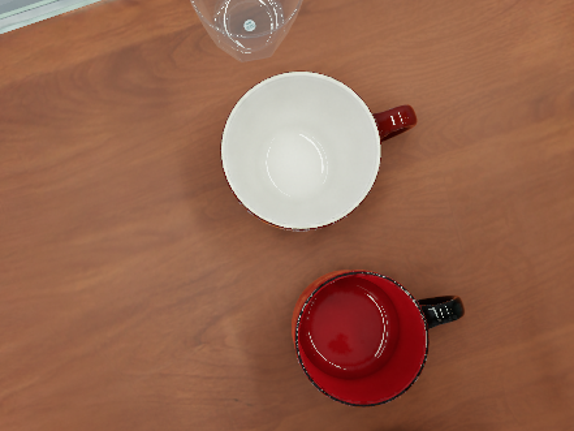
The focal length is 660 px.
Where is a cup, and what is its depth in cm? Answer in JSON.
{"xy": [290, 145], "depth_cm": 53.3}
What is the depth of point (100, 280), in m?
0.53
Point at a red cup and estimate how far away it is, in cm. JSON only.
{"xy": [357, 363], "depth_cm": 51.2}
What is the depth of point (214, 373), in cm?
52.2
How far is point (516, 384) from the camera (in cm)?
51.4
